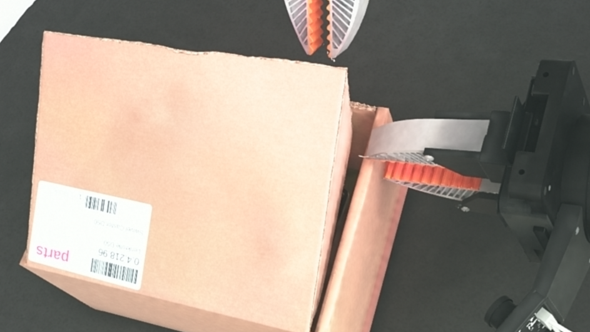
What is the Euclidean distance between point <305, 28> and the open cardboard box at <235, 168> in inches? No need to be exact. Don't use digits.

three inches

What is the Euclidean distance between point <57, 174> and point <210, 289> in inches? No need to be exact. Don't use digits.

four inches

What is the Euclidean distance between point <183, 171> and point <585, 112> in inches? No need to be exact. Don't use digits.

seven inches

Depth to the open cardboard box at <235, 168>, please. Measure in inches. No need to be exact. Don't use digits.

sixteen inches

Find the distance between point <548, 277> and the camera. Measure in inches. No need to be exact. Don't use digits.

thirteen inches

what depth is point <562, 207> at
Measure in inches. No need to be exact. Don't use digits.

fourteen inches

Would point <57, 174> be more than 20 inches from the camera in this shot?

nope

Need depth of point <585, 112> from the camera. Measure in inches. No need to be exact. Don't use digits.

fifteen inches

